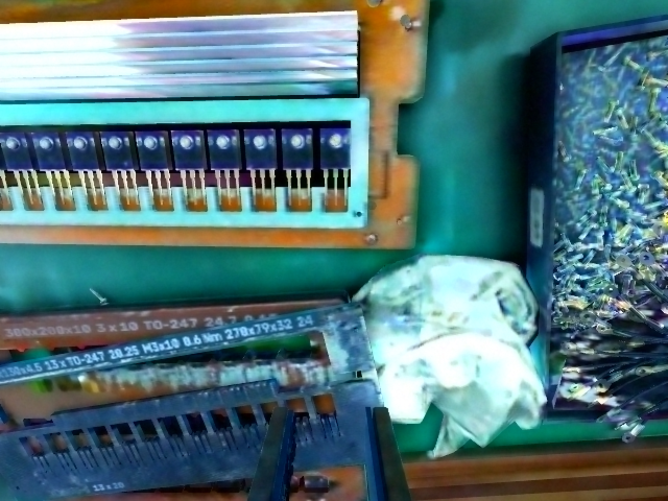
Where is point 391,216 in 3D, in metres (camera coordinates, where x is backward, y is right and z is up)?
(-0.204, 0.033, 0.019)

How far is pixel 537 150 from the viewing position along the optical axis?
0.203 metres

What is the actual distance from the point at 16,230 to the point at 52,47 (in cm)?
11.5

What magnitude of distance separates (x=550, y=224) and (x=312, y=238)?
131mm

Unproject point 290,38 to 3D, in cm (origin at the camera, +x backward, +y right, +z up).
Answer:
(-17.0, -2.0, 10.0)

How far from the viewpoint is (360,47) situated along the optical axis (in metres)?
0.181

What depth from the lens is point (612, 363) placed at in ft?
0.710

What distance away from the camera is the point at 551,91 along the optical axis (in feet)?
0.593

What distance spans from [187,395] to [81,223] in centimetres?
13.9

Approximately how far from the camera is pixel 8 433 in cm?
29.3

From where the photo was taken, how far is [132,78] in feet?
0.574

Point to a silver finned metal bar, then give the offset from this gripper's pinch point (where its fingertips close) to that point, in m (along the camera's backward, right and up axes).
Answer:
(273, 55), offset (-0.033, -0.028, 0.168)

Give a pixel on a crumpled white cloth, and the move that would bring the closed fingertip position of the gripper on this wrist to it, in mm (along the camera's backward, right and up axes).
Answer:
(482, 328), offset (-79, 94, 23)

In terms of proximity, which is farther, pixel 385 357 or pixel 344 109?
pixel 385 357

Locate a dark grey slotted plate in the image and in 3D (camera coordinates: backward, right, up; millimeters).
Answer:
(109, 463), at (-293, -182, -173)

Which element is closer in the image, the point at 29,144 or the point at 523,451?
the point at 29,144

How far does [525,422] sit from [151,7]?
1.060ft

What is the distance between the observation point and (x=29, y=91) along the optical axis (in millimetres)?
181

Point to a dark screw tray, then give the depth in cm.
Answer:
(548, 143), 18.9 cm

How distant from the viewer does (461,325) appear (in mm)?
231

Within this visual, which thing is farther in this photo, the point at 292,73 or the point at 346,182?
the point at 346,182
